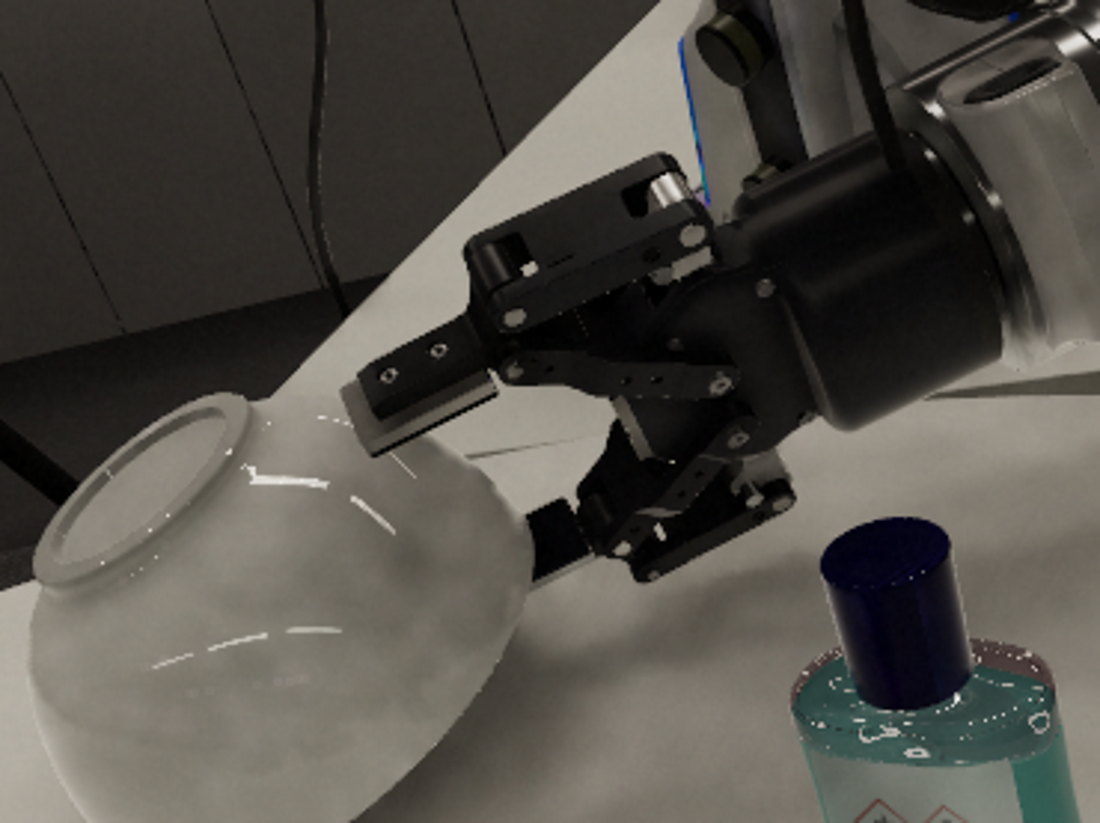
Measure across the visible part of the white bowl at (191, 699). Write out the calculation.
True size ≈ 13.9 cm
Opposite edges: (71, 802), (436, 436)
Size in the image = √((436 - 71)² + (802 - 436)²) = 517 px
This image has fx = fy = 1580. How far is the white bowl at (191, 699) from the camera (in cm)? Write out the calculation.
Distance = focal length · true size / size in the image = 1580 · 13.9 / 517 = 42.5 cm
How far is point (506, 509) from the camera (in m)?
0.459
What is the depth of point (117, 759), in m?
0.407
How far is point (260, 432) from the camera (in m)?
0.429
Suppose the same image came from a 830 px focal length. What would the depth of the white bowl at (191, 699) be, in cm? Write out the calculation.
Distance = focal length · true size / size in the image = 830 · 13.9 / 517 = 22.3 cm
